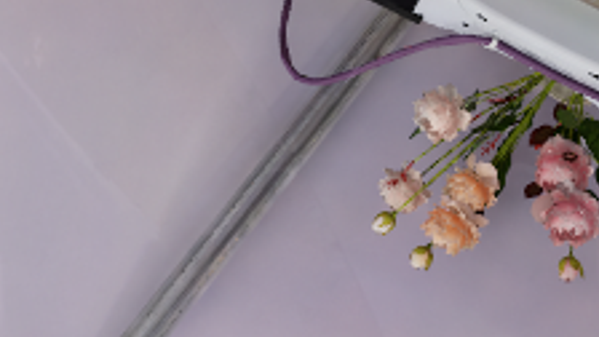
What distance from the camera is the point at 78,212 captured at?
4.614 feet

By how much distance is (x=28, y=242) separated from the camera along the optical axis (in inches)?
53.86

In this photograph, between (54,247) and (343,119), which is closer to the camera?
(54,247)

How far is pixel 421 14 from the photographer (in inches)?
35.53

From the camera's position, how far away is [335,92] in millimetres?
1615

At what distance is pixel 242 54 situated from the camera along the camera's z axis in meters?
1.517

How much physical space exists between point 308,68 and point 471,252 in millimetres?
351

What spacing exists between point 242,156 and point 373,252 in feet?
0.711

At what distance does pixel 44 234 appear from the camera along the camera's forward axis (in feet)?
4.529

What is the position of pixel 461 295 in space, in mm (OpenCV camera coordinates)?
(177, 139, 1378)

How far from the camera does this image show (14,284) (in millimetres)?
1372

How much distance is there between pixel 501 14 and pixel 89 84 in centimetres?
62.0

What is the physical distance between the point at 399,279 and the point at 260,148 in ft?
0.894

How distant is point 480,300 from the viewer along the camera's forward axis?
4.471 feet

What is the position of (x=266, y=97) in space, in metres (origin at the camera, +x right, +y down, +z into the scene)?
(-0.041, -0.088, 1.567)
